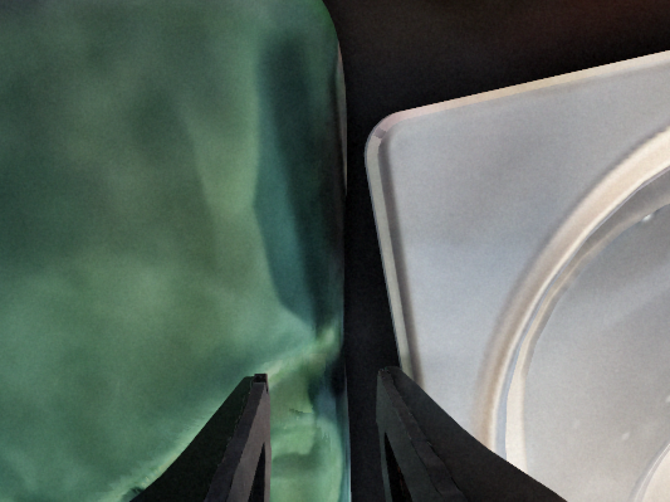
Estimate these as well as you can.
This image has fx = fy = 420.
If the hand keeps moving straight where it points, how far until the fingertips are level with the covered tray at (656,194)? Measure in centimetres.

3.0

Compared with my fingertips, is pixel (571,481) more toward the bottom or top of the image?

Bottom

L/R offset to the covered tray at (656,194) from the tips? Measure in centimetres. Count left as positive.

-8.7

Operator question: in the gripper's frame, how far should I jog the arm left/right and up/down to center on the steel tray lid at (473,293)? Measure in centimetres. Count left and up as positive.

[-3.7, +1.7]

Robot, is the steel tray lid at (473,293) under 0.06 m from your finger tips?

Yep

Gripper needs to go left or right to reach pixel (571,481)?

right

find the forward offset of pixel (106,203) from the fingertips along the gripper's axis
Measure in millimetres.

25

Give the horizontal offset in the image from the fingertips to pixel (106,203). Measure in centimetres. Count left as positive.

+5.1

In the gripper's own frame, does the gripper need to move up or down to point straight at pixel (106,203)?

up

